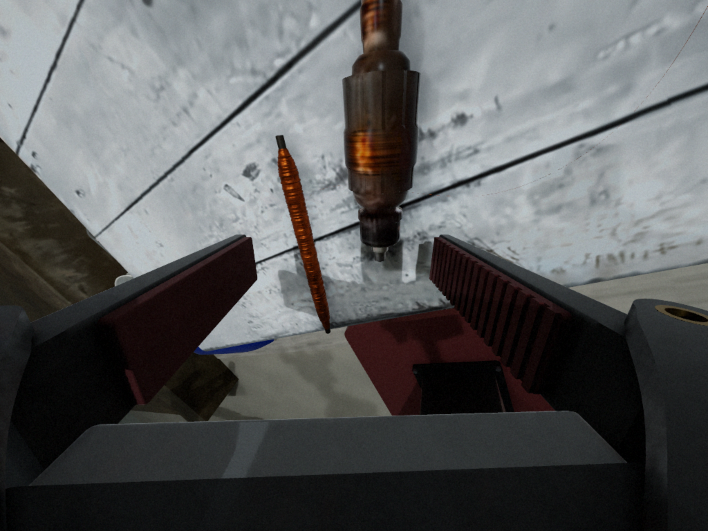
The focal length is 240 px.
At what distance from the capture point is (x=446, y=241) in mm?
103

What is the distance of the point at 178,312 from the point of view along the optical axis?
6.1 centimetres

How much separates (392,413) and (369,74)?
0.836 metres

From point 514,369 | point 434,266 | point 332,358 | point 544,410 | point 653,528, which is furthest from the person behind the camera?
point 332,358

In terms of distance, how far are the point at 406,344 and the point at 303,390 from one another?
21.44 inches

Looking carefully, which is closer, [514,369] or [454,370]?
[514,369]

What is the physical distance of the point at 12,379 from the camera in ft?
0.087

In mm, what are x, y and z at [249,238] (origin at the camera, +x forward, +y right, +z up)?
(106, -47, 12)

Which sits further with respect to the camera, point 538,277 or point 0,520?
point 538,277

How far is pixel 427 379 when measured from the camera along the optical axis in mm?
554

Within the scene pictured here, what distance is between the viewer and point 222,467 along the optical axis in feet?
0.067

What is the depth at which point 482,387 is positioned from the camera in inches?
19.16

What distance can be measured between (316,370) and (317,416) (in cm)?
31.8

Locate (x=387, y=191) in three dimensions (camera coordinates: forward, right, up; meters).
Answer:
(0.111, 0.016, 0.035)

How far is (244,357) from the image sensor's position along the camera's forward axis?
90.0 centimetres

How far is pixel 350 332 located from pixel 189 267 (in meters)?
0.552

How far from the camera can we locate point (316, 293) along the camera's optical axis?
0.189m
